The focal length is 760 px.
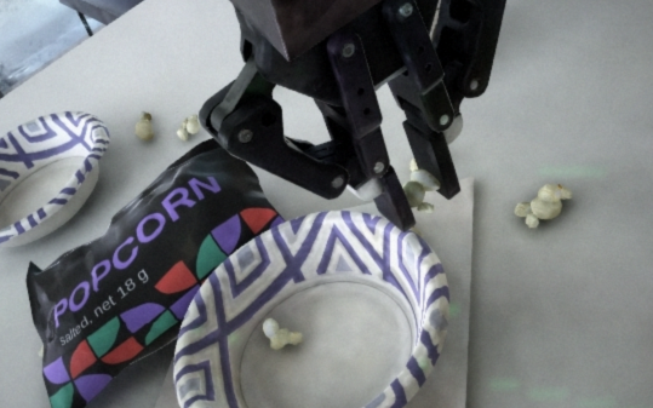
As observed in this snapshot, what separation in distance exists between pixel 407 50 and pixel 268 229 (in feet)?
0.67

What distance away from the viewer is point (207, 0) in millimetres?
801

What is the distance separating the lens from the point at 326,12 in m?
0.16

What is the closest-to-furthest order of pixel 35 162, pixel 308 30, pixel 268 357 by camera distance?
pixel 308 30 < pixel 268 357 < pixel 35 162

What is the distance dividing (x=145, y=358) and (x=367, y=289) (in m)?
0.14

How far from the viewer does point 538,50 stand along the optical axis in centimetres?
53.7

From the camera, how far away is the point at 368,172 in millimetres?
302

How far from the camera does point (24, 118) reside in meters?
0.76

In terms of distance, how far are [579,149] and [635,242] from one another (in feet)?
0.27

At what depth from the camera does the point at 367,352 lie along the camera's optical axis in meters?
0.40

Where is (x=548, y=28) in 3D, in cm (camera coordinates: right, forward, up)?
(16.2, 55.1, 12.9)

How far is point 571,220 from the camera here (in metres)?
0.42

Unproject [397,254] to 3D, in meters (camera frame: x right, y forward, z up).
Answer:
(0.038, 0.407, -0.027)

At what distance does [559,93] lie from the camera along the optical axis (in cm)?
49.6

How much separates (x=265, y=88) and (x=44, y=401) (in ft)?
0.98

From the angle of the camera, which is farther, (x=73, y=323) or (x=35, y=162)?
(x=35, y=162)

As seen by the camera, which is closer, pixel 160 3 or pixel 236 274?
pixel 236 274
